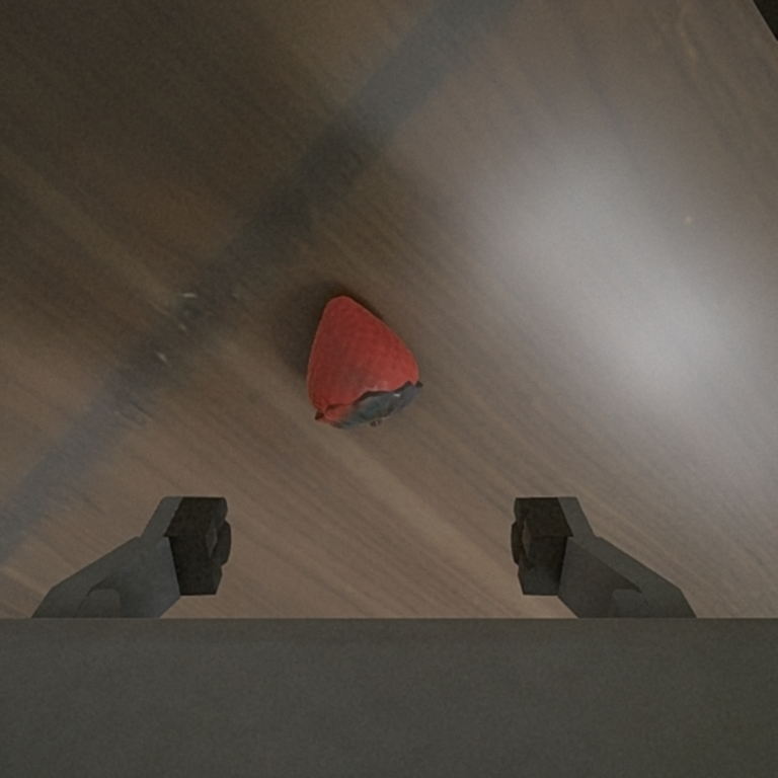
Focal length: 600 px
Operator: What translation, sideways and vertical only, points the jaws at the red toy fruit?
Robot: 0.010 m to the left and 0.016 m up
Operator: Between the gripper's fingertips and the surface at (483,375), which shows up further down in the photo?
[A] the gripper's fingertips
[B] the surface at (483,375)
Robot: A
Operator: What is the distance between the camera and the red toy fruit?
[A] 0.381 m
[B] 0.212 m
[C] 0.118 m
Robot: B
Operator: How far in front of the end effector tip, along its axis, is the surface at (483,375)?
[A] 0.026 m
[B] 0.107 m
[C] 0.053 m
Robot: B
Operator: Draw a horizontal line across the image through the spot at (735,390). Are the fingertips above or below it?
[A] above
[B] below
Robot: B
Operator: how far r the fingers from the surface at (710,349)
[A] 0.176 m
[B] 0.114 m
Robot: A
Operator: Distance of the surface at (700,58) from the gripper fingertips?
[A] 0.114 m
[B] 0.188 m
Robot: B
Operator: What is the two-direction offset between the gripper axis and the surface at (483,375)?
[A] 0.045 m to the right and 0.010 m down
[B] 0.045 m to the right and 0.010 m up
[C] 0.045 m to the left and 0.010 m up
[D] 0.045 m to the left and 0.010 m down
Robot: A
